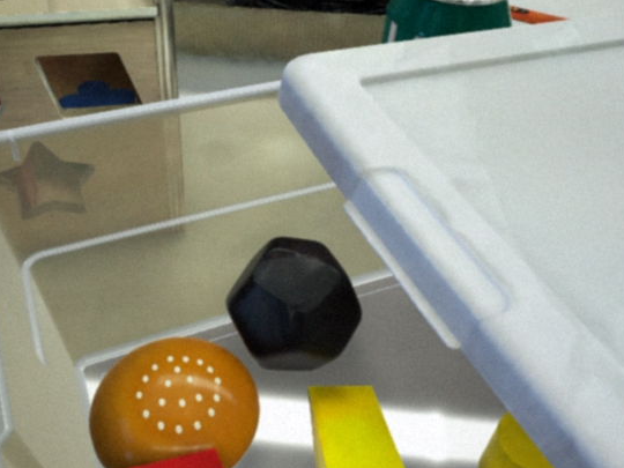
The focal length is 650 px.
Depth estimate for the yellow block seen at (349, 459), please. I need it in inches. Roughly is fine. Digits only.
10
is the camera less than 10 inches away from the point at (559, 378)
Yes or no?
yes
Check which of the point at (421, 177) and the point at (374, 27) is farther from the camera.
point at (374, 27)
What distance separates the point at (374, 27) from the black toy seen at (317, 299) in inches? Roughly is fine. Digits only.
12
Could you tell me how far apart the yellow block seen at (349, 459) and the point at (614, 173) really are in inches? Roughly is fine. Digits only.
5
